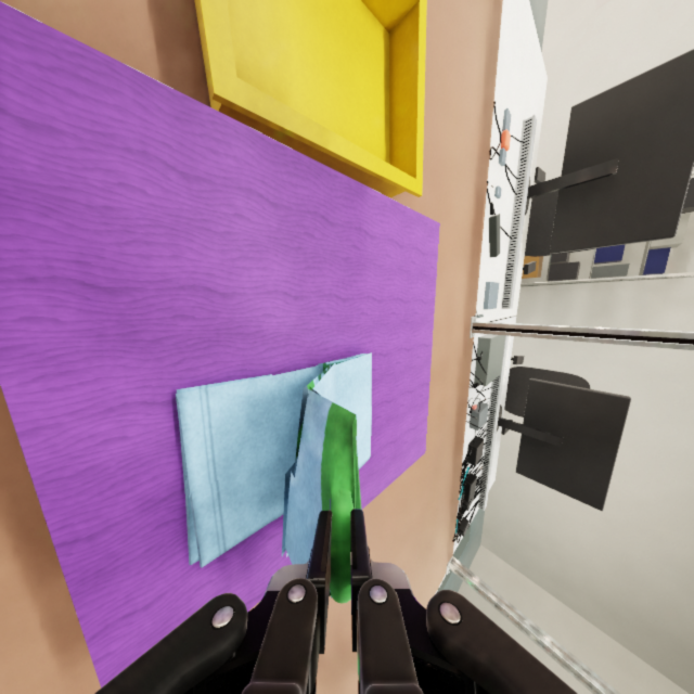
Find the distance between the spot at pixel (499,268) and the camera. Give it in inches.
Roughly 39.6 inches

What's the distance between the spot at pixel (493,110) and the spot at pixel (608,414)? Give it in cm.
Roughly 135.2 centimetres

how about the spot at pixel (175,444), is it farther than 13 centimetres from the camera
Yes

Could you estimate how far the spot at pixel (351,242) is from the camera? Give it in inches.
Roughly 10.2 inches

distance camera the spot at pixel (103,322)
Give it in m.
Roughly 0.136 metres

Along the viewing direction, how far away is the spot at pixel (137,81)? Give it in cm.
Roughly 13.2 centimetres

